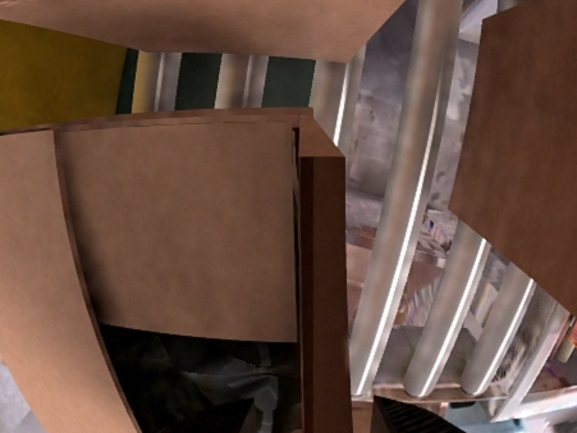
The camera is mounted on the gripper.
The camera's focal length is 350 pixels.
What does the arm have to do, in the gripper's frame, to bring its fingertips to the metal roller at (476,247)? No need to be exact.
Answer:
0.10 metres right, 0.05 metres up and 0.10 metres forward
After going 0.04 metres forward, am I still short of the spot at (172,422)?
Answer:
No
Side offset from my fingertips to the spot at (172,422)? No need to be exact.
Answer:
0.06 metres left
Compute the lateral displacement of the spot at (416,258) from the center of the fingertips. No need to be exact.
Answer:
0.14 metres right
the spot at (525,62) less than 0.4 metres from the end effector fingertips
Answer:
Yes
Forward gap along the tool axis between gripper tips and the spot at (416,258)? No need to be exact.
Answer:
0.36 metres
